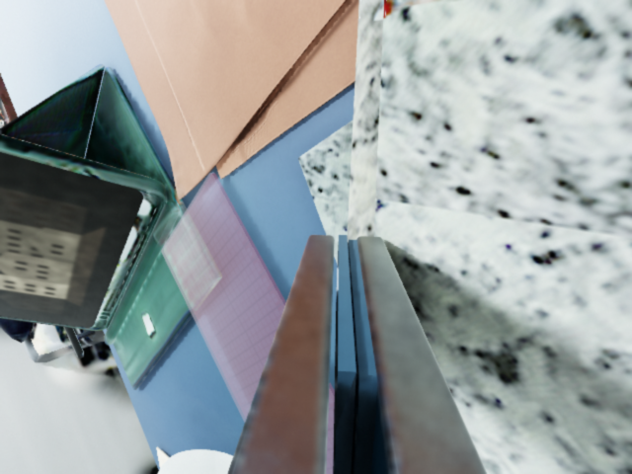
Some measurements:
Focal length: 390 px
As far as I can tell, the translucent pink ruler seen at x=206, y=247 is 251 millimetres from the camera.
The estimated distance from the brown cut panel seen at x=335, y=72 to the point at x=225, y=82 is 74 millimetres.
The camera is separated from the brown cut panel seen at x=335, y=72 by 164 millimetres.
The actual distance between the translucent pink ruler seen at x=206, y=247 and the point at x=343, y=94 is close to 136 millimetres.
The point at x=225, y=82 has a depth from the camera of 210 millimetres.
The range from the camera to the point at x=282, y=267 is 217 millimetres.
Ranking the point at x=509, y=198 and the point at x=343, y=94 by depth, the farther comes out as the point at x=343, y=94.
